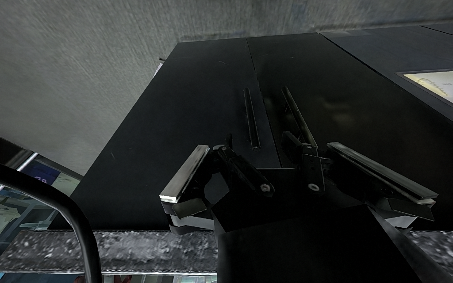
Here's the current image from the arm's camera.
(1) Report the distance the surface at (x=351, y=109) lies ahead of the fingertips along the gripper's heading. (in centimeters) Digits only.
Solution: 12.4
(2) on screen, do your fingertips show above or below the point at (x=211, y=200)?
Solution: above
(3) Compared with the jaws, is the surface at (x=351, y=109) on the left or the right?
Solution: right
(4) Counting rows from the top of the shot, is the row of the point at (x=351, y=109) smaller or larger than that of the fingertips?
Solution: smaller
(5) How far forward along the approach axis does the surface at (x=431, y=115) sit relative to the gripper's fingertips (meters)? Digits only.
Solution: 0.101
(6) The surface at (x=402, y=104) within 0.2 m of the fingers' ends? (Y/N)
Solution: N
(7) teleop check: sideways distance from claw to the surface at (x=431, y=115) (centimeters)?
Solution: right by 33.7
